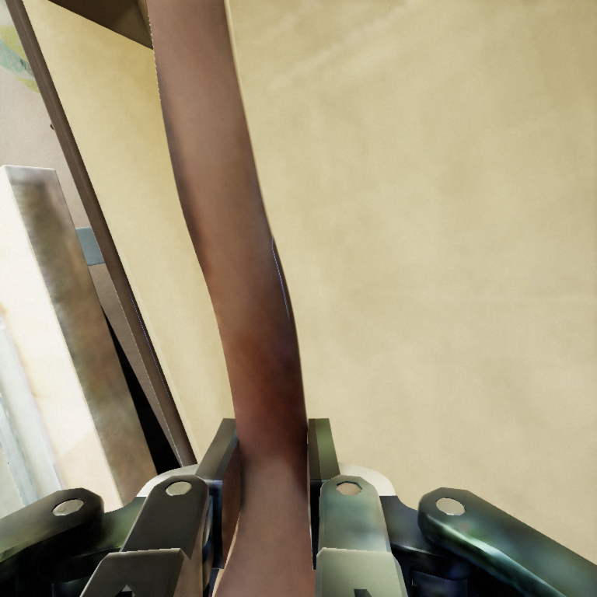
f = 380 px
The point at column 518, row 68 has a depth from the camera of 0.164m.
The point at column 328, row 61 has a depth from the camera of 0.197m.
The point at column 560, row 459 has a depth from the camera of 0.188m.
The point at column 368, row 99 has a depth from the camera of 0.193m.
